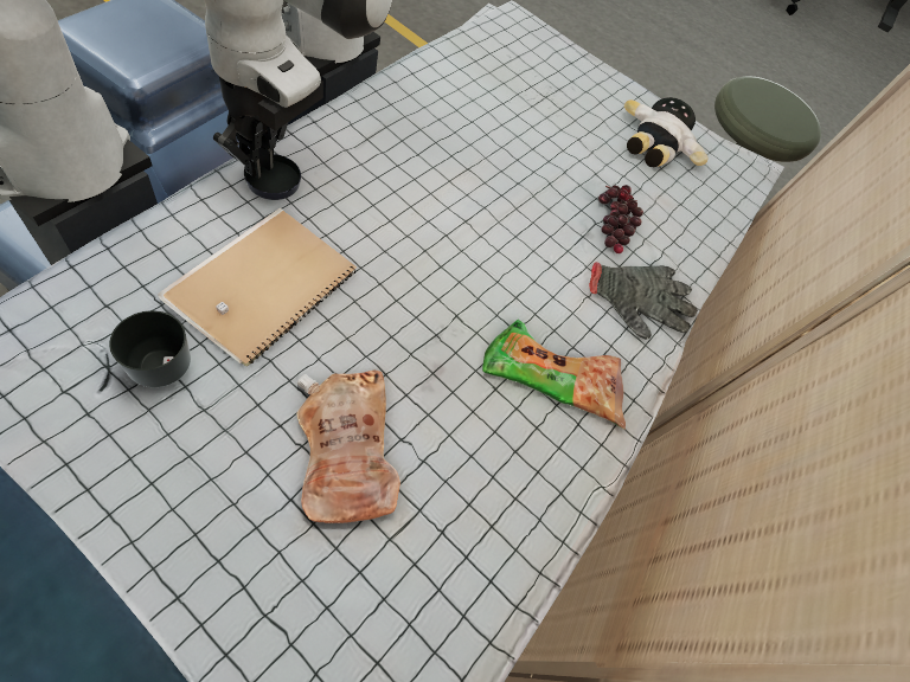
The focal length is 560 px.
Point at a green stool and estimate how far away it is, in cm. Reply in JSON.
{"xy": [775, 132], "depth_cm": 146.3}
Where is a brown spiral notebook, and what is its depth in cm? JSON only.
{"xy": [276, 283], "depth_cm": 74.9}
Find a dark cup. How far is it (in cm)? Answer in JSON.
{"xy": [152, 329], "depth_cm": 65.7}
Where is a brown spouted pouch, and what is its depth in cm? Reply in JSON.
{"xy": [332, 409], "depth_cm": 66.8}
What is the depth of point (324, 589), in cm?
58.9
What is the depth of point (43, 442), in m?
0.60
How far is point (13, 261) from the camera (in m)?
1.17
